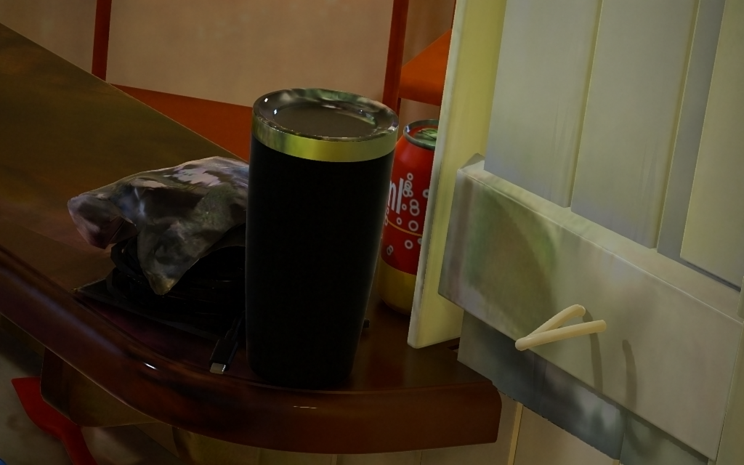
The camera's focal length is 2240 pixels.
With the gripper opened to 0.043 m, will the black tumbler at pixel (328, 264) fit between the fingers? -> No.
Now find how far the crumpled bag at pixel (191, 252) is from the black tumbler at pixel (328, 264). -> 0.1 m.
